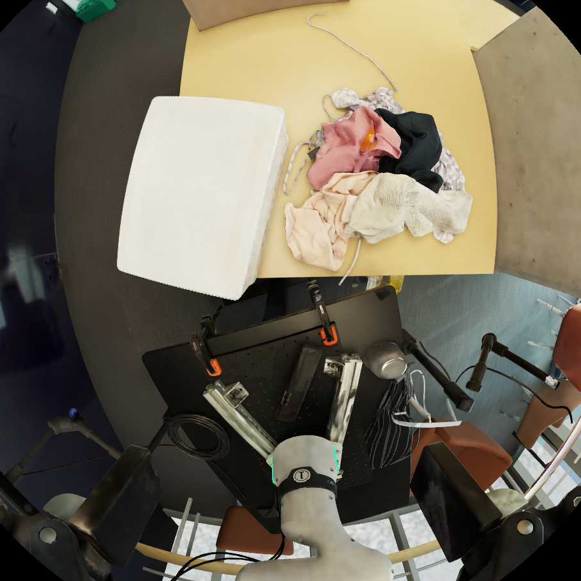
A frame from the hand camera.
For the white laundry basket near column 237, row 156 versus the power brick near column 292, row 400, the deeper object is the power brick.
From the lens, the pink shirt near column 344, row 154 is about 0.47 meters away.
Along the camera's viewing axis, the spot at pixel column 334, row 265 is 0.57 meters out.
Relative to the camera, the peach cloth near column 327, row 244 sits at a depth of 0.54 meters.
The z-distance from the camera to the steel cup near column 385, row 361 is 0.49 meters.
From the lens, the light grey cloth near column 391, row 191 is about 0.45 meters away.
